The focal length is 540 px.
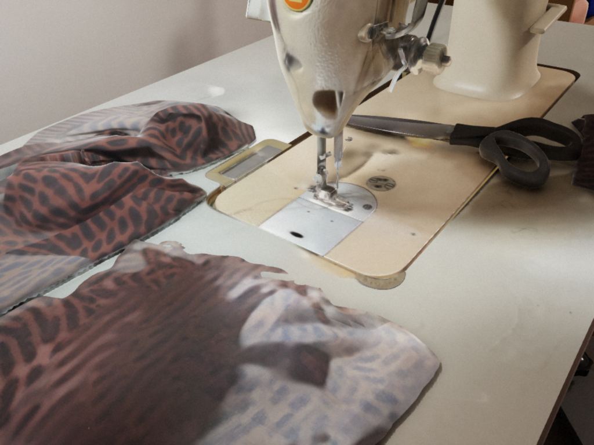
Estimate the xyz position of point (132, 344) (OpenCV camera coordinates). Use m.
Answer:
(-0.091, 0.067, 0.299)

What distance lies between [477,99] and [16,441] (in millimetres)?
548

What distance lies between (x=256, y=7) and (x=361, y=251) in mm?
190

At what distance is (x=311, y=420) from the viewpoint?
10.74 inches

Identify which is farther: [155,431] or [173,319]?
[173,319]

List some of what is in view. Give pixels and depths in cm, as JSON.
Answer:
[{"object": "scissors", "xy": [503, 139], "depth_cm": 48.5}]

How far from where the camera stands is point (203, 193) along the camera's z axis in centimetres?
45.9

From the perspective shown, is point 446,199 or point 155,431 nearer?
point 155,431

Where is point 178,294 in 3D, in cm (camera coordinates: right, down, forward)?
(-7.2, 4.4, 33.0)

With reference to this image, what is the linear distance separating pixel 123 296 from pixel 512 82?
0.493 meters

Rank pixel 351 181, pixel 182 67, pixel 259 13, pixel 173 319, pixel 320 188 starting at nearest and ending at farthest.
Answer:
pixel 173 319 → pixel 259 13 → pixel 320 188 → pixel 351 181 → pixel 182 67

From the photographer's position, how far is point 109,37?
76.7 cm

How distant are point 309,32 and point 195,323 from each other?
7.45 inches

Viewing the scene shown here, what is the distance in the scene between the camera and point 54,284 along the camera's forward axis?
14.64 inches

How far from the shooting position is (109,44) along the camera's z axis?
769 millimetres

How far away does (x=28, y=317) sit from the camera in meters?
0.326

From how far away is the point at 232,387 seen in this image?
0.282 meters

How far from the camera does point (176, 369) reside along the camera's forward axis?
286 mm
